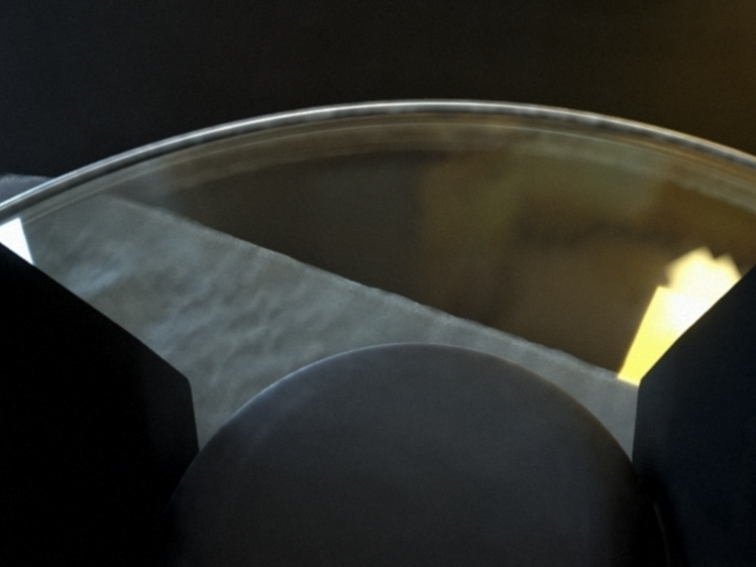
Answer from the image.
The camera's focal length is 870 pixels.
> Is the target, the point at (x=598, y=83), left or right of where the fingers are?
right
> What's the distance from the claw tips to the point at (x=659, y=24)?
around 19.2 cm
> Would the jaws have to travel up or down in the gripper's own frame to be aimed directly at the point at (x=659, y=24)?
up
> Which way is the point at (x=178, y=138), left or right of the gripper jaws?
left
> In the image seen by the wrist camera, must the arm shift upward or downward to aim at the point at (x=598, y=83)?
up
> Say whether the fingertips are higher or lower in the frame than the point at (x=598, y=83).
lower
